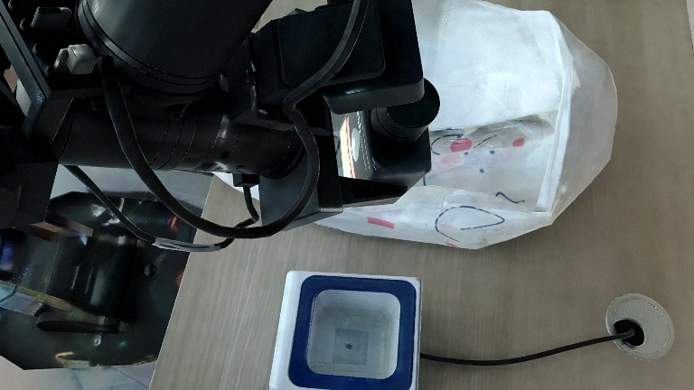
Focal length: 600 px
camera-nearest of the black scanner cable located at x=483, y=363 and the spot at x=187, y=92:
spot at x=187, y=92
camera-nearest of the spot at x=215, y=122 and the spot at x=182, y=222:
spot at x=215, y=122
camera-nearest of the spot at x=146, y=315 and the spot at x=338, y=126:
spot at x=338, y=126
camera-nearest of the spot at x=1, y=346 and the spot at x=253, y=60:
spot at x=253, y=60
